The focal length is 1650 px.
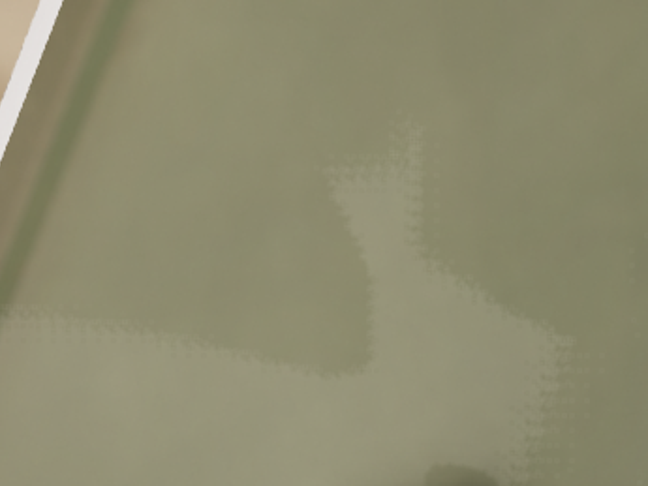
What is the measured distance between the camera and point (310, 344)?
0.124 metres

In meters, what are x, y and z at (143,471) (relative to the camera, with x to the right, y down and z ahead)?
(-0.014, 0.017, 0.126)

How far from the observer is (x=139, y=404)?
0.408 feet

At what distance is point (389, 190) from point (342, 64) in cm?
1.0

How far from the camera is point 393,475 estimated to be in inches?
5.07

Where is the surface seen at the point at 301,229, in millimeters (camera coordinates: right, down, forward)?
(-2, -1, 121)

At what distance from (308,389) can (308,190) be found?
0.052 feet

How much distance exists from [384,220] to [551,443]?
2.4cm

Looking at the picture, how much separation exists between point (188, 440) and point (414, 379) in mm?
18

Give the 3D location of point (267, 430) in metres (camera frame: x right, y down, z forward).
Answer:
(-0.004, 0.014, 0.126)

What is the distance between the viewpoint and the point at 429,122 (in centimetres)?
11.9

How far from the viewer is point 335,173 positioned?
0.119 metres

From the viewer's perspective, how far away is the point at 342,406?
12.6 centimetres

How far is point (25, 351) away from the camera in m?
0.122

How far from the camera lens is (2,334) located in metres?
0.121

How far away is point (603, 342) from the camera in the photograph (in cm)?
12.7

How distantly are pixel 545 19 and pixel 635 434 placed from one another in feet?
0.115
